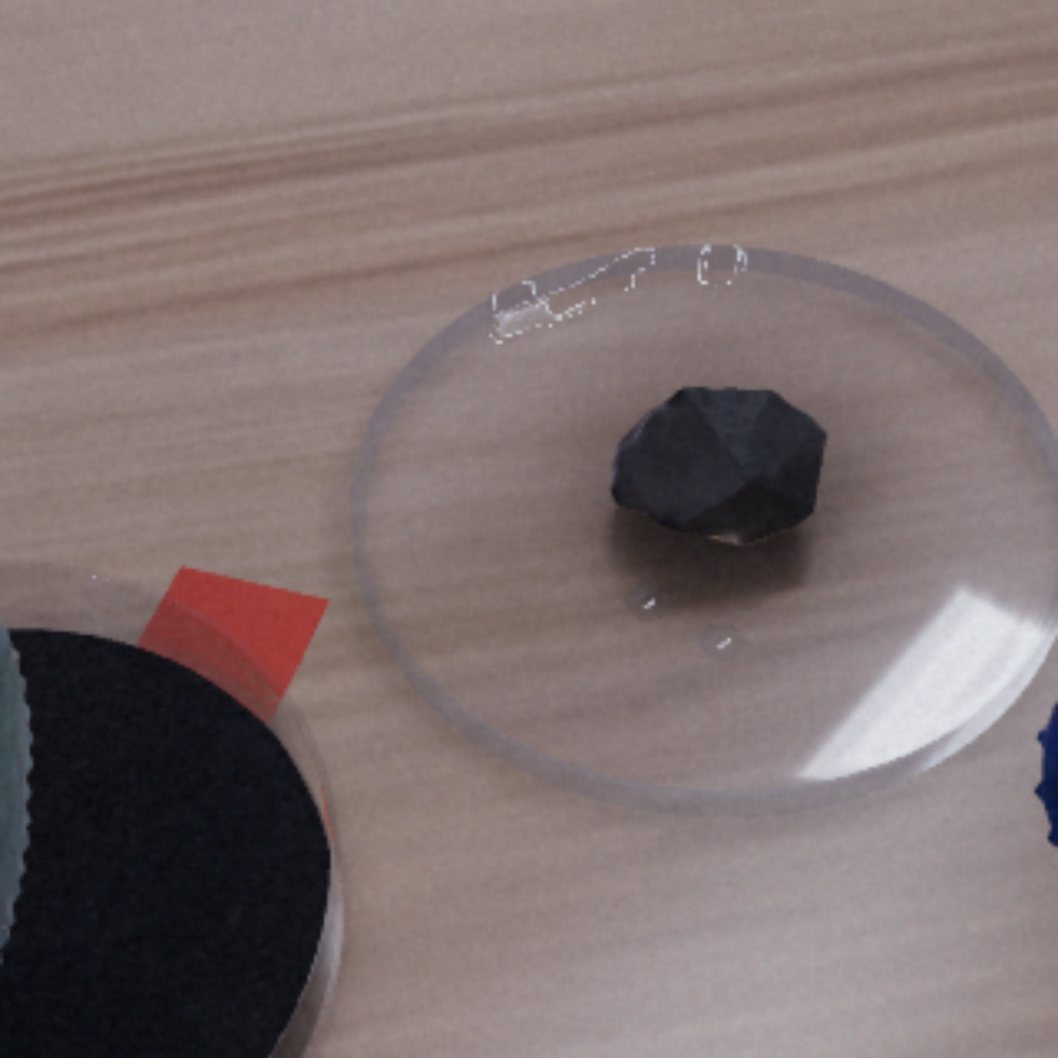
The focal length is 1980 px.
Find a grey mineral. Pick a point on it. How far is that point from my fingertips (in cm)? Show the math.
Where the fingertips would meet: pixel (555, 707), depth ≈ 11.6 cm
Grey mineral: pixel (772, 451), depth ≈ 24.3 cm
Forward = object depth − fingertip depth = 24.3 − 11.6 = 12.7 cm
Right of the fingertips ≈ 2.7 cm
Down from the fingertips ≈ -2.0 cm
Distance = √(forward² + right² + down²) = √(12.7² + 2.7² + (-2.0)²) = 13.1 cm
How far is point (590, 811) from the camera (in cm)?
22.9
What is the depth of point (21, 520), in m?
0.26
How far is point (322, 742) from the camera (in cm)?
23.6
